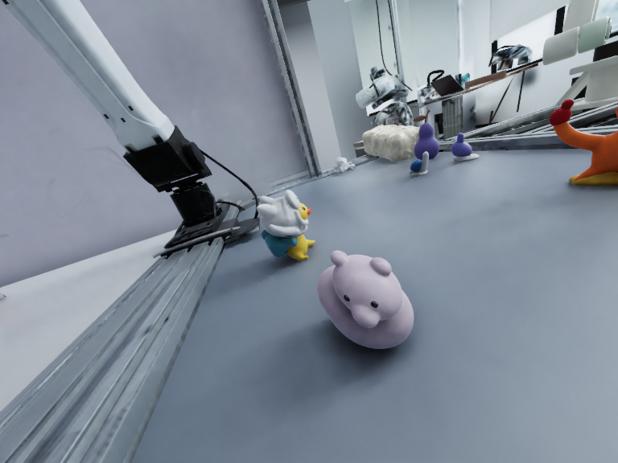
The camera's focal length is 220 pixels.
Is the point at column 484, row 444 more than 4 cm from where the picture was taken? Answer yes or no. Answer: yes
How far off is the purple toy pear @ column 423, row 144 from whoever took this picture? Answer: 42.1 cm
Please identify which of the orange toy @ column 601, row 149 and the toy snail @ column 418, row 170 is nearest the camera. Answer: the orange toy
